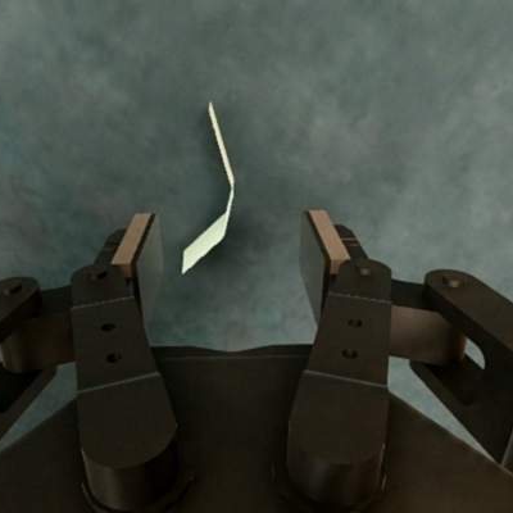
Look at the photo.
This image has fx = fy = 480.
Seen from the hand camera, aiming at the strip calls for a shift down.
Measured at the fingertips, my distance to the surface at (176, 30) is 0.084 meters.
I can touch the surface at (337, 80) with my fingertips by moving 0.041 meters right, 0.043 meters up and 0.055 meters forward.
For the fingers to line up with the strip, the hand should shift 0.017 meters left.
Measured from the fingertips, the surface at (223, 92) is 0.067 meters away.
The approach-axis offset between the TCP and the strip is 0.045 meters.
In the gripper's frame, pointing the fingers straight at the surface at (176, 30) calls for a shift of 0.020 meters left and 0.061 meters up.
